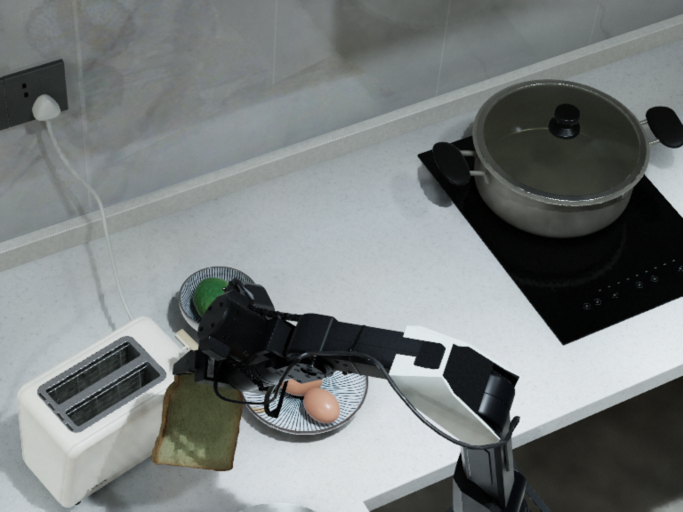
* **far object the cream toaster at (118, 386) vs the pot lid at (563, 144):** The pot lid.
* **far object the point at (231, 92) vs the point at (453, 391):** The point at (231, 92).
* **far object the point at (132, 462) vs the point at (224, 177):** The point at (224, 177).
